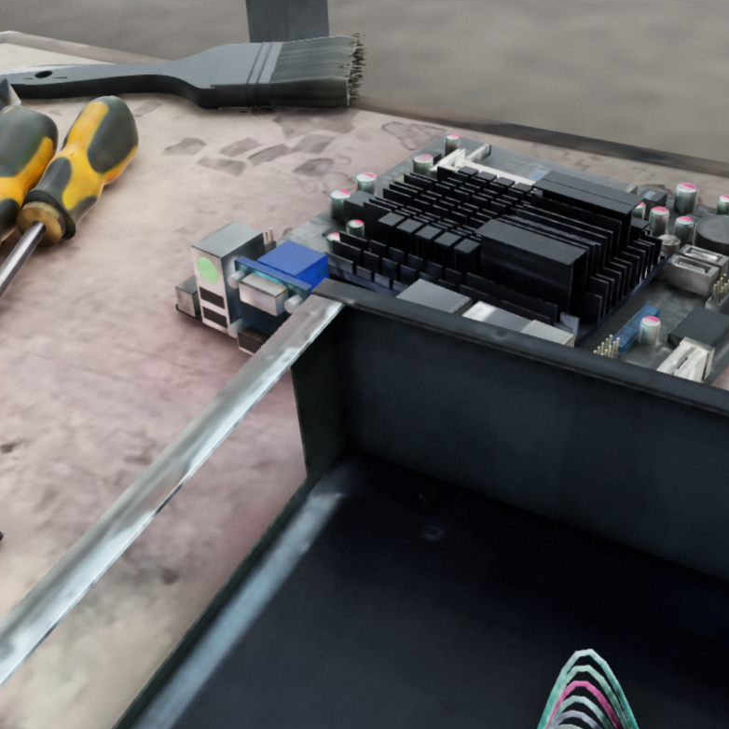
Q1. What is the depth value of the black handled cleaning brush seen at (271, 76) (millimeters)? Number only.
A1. 508

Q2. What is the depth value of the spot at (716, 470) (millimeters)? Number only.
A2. 240

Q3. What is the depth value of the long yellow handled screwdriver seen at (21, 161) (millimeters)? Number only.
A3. 420

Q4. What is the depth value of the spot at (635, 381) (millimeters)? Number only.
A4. 229

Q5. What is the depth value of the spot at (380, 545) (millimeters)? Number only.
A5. 270

